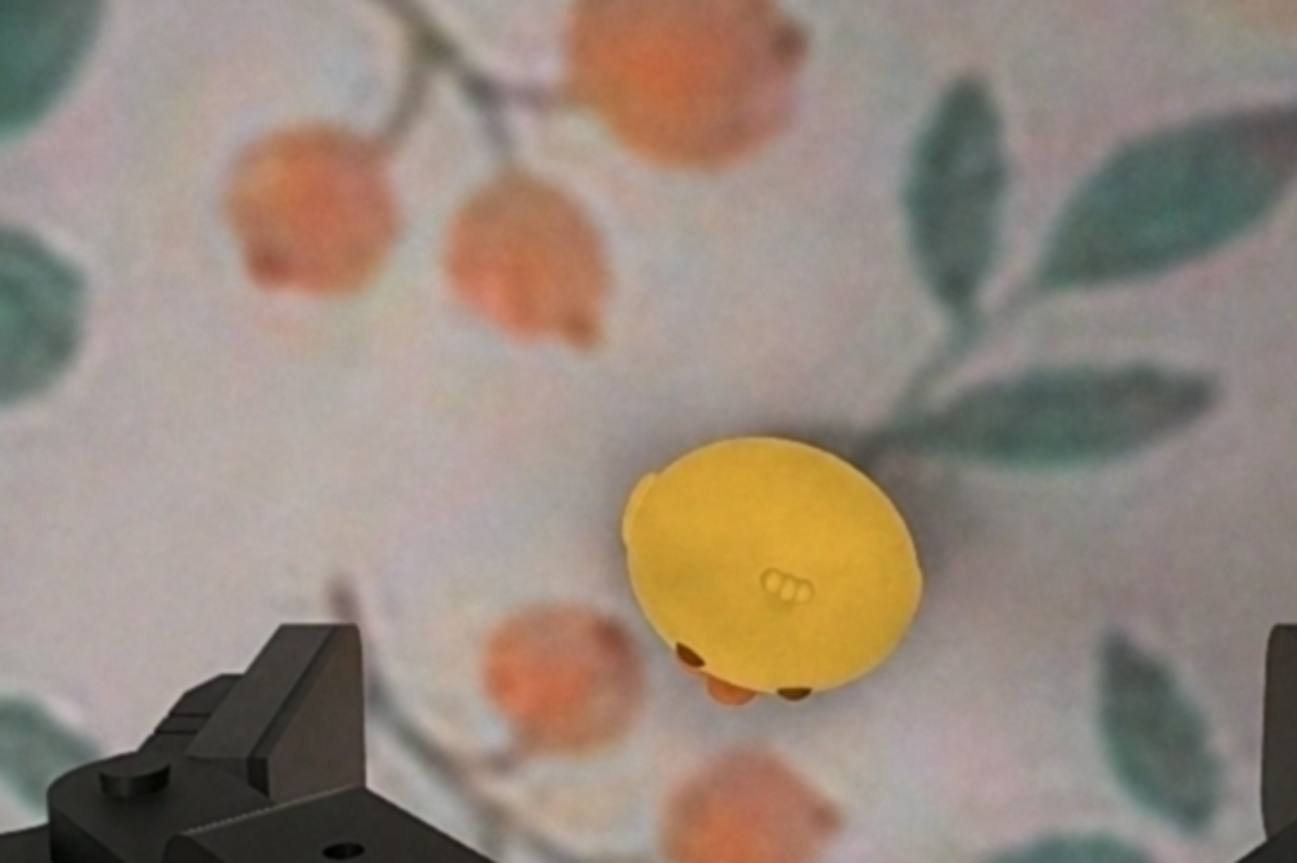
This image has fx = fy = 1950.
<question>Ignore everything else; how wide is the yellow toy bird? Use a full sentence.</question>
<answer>A grasp on the yellow toy bird requires a jaw opening of about 1.3 in.</answer>
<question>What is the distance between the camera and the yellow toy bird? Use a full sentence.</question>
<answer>The z-distance from the camera to the yellow toy bird is 8.9 in.</answer>
